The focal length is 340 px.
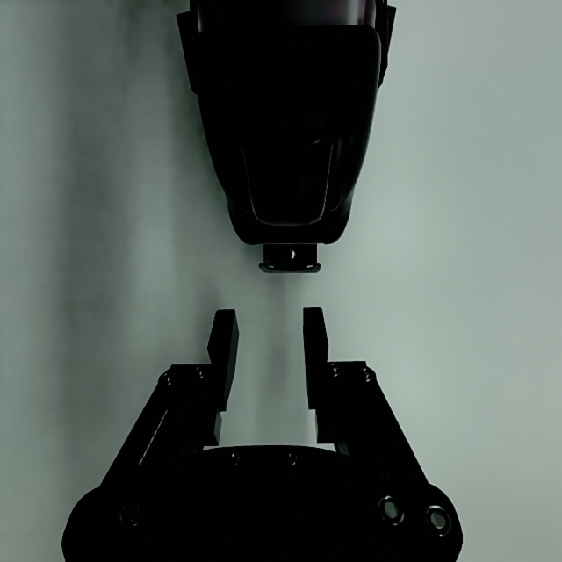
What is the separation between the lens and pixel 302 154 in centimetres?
8.0

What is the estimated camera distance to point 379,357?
17.7 cm

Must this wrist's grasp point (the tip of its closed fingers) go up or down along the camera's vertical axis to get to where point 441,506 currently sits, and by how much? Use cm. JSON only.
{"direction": "down", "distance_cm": 3.5}

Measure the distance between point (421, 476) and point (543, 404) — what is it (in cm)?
13.3

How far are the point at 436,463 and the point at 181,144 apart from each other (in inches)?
8.25

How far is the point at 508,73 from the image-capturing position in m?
0.178

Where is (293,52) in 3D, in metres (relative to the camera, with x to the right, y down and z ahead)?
(0.003, -0.047, 0.070)

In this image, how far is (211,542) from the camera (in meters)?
0.076

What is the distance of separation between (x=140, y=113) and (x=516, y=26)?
0.200 meters

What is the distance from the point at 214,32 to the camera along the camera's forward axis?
7.1 cm

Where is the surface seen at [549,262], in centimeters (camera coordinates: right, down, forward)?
(13.8, -1.0, 17.7)

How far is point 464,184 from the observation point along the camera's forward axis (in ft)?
0.583

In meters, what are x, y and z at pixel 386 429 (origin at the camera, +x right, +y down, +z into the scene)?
(0.030, 0.042, 0.098)

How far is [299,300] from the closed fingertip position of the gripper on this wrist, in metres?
0.041

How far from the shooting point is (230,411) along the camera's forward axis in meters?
0.176

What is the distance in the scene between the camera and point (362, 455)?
0.305 ft

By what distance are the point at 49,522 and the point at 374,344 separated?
18.9cm

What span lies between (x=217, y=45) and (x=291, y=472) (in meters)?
0.099

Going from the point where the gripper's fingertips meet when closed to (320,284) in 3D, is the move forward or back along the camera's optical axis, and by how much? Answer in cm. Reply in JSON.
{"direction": "forward", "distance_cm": 3.8}

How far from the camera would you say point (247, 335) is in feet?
0.579

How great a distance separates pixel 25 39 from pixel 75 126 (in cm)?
5.2

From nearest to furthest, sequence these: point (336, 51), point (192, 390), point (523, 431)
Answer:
1. point (336, 51)
2. point (192, 390)
3. point (523, 431)

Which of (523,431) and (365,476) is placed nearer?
(365,476)

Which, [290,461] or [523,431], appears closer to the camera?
[290,461]

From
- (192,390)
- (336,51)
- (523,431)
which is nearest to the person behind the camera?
(336,51)

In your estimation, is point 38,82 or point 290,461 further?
point 38,82

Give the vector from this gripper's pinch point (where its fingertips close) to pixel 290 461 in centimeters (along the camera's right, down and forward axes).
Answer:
(0.7, 2.9, -5.2)
